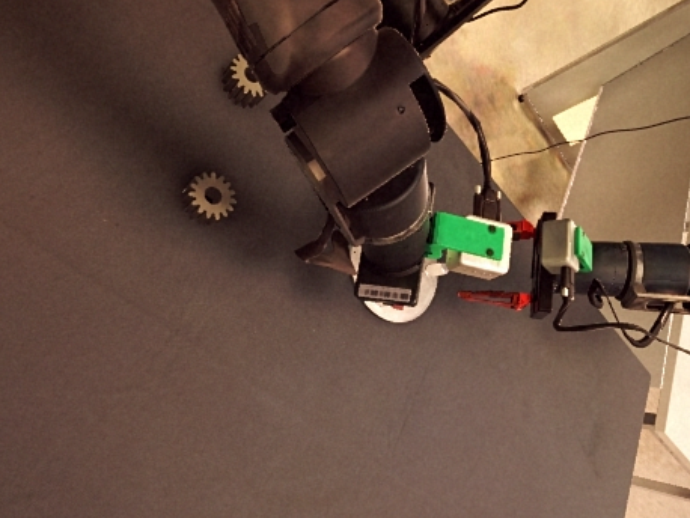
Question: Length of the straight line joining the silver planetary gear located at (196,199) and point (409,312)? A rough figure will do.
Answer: 28 centimeters

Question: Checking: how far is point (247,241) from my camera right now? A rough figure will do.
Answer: 41 centimeters

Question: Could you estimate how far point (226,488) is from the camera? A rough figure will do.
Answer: 36 centimeters

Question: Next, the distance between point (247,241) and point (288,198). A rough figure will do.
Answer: 7 centimeters

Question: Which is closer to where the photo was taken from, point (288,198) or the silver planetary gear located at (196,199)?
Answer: the silver planetary gear located at (196,199)

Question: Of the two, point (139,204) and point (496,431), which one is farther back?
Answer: point (496,431)

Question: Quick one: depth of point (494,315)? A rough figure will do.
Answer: 62 centimeters

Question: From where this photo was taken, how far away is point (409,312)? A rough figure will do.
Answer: 51 centimeters

